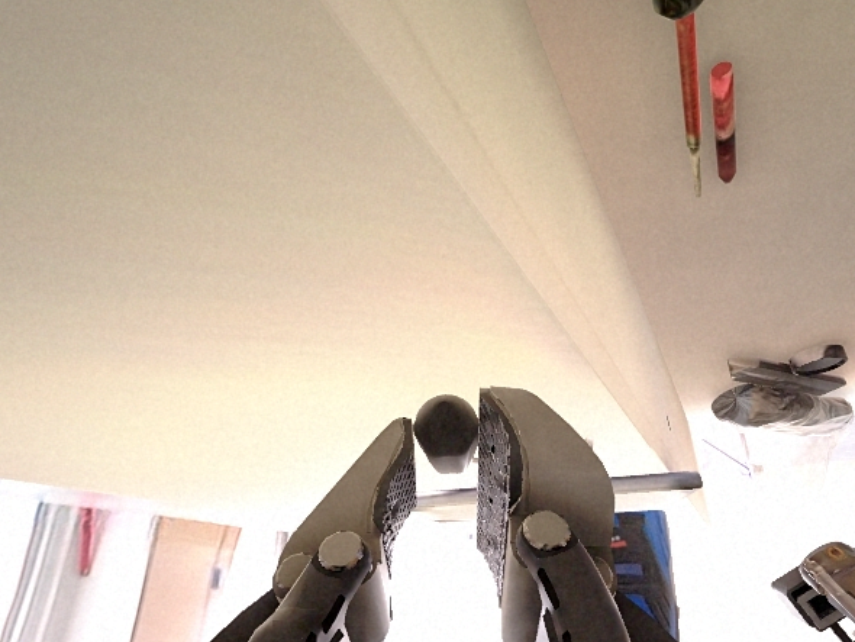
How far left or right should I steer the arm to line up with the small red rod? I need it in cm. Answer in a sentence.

My estimate is 13.2 cm to the right.

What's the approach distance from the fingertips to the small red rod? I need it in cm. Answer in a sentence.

I'd say 15.1 cm.

